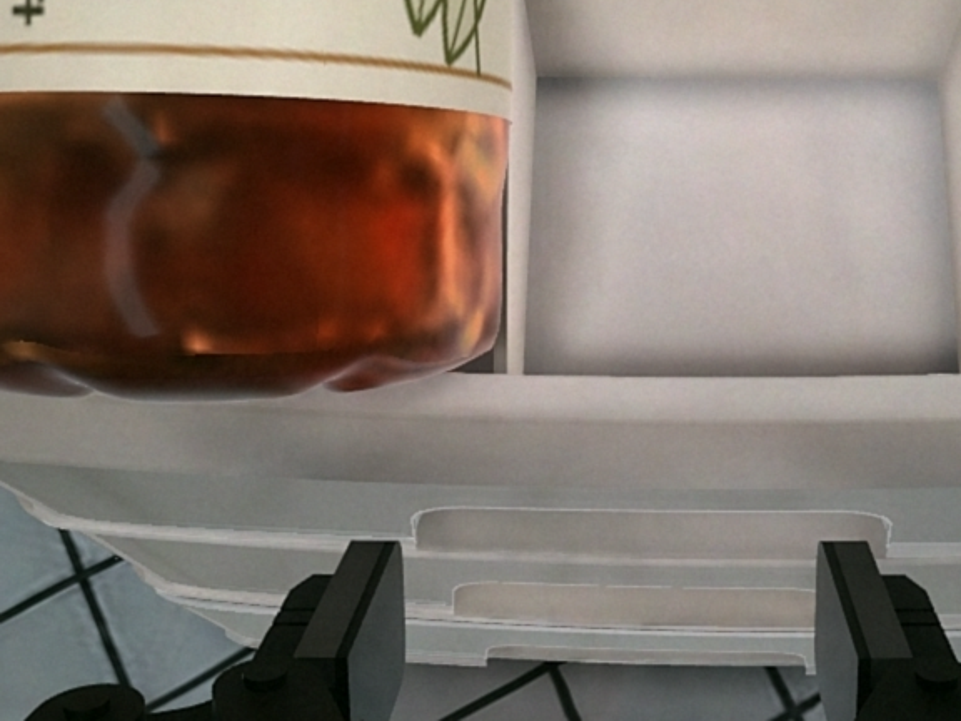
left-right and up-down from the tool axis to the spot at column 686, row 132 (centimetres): right: 1.1; up: 6.8
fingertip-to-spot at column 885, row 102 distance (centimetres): 8.3
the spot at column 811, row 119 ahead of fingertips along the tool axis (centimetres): 1.1
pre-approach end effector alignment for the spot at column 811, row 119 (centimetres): right: 2.9; up: 6.9
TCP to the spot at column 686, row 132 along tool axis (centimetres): 1.0
